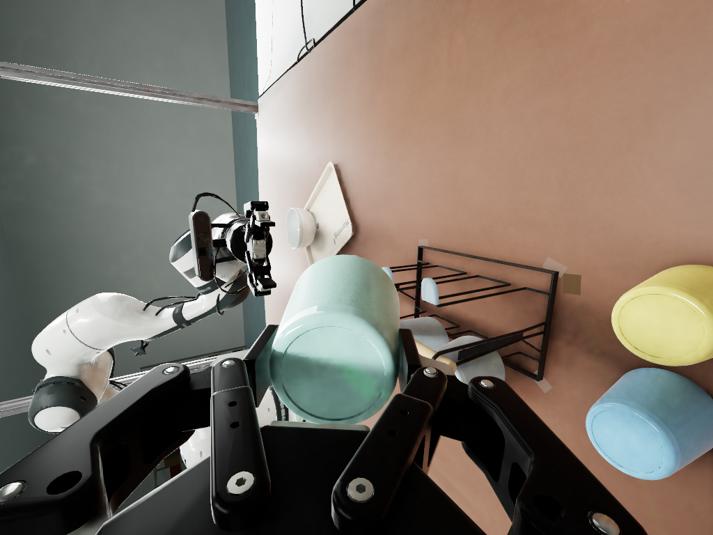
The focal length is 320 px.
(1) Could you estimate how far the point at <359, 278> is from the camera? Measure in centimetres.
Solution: 17.2 centimetres
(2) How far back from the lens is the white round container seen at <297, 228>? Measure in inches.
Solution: 39.0 inches
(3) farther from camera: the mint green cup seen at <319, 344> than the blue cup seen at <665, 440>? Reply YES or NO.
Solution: NO
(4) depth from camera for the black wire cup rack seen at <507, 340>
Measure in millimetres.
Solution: 336 millimetres
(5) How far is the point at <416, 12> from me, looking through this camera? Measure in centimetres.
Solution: 51.0 centimetres
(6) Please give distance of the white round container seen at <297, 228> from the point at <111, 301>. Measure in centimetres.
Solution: 50.6 centimetres
